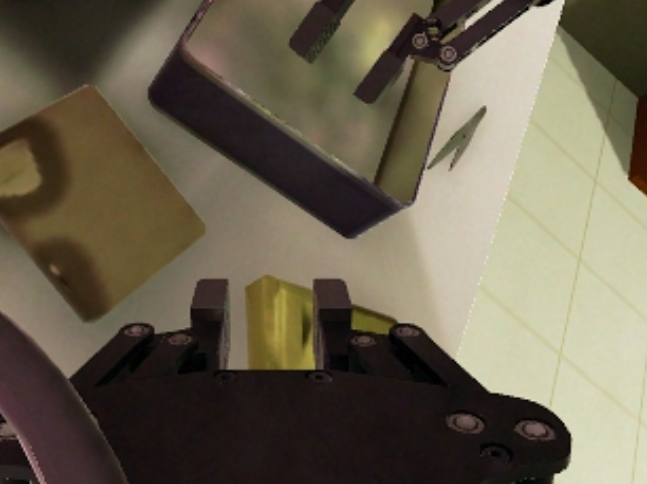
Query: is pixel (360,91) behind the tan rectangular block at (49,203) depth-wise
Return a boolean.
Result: false
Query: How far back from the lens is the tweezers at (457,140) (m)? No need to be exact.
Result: 0.46 m
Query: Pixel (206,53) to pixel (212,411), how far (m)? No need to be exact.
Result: 0.29 m
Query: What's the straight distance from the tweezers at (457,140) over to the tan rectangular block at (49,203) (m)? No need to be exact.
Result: 0.28 m
